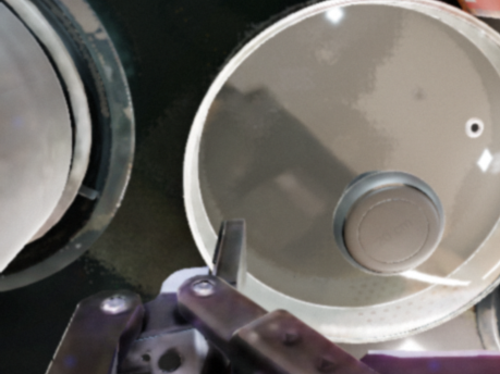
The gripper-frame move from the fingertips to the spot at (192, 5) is 8 centimeters left, 7 centimeters up and 13 centimeters forward.
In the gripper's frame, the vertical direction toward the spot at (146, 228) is down.
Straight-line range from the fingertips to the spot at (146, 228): 18 centimeters.
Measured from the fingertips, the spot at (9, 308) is 27 centimeters away.
